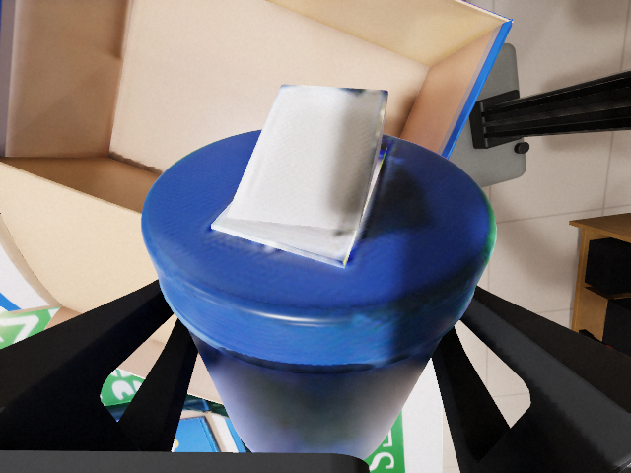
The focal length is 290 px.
**What's the depth to the surface at 58,176?**
224 millimeters

**What's the depth to the surface at 330,387?**
61 millimeters

**What's the depth to the surface at 27,6?**
199 millimeters

**What's the depth to the surface at 435,283?**
50 millimeters

**What's the depth to the surface at 153,140?**
313 millimeters

